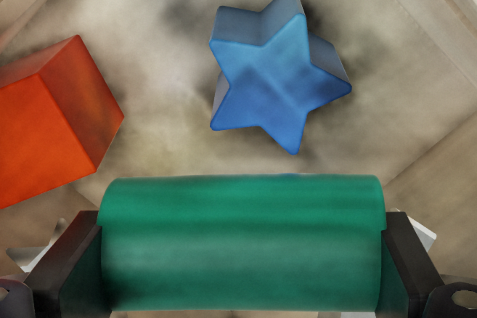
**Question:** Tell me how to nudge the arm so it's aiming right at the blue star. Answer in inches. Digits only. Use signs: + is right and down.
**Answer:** 0.3, -1.2

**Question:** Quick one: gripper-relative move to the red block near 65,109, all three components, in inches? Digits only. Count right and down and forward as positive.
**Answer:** -1.8, -1.0, 0.8

